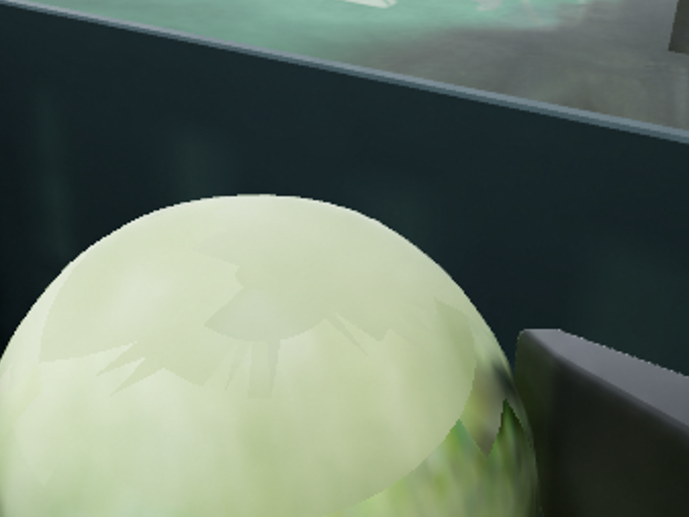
Distance of point [82, 146] from camera < 27cm?
Answer:
No
What is the distance between the camera and point [530, 125]?
Answer:
Point [530, 125] sits about 42cm away.
Depth of point [33, 438] from the viewer?
Answer:
The camera is 8cm from point [33, 438].
